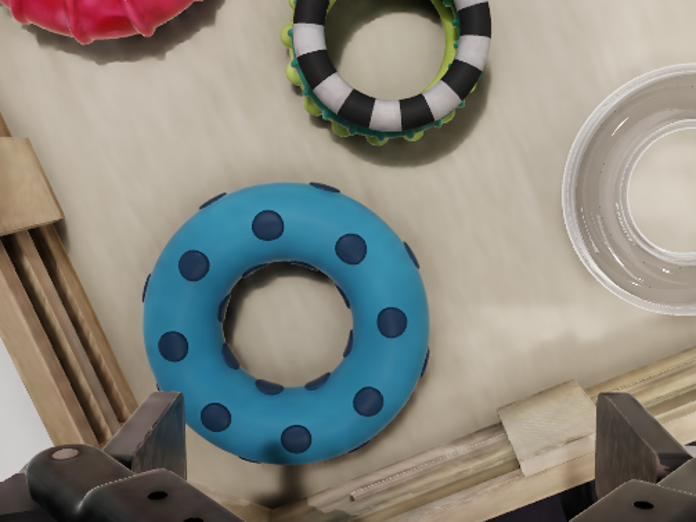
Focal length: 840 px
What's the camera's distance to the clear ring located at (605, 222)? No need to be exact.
About 27 cm.
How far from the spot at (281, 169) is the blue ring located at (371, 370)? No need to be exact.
The distance is about 8 cm.
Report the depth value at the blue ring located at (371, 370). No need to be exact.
Somewhere near 27 cm.
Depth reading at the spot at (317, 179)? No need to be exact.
Around 29 cm.
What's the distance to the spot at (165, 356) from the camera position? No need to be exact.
Estimated at 27 cm.
